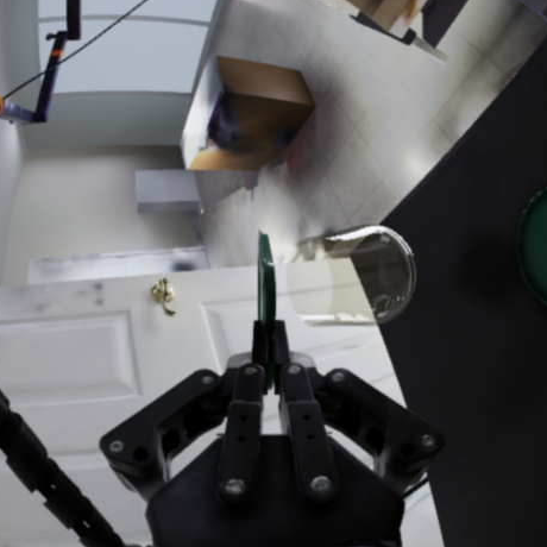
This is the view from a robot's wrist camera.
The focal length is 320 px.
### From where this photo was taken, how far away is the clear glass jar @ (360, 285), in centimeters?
Roughly 22.9 centimeters.

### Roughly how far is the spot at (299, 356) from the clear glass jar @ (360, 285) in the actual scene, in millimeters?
About 99 millimeters, straight-line.

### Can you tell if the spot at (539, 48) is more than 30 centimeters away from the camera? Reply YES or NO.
NO

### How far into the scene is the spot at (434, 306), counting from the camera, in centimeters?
Somewhere near 26.2 centimeters.

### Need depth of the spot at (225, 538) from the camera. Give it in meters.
That's 0.069 meters.

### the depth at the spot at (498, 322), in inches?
The spot at (498, 322) sits about 8.0 inches away.

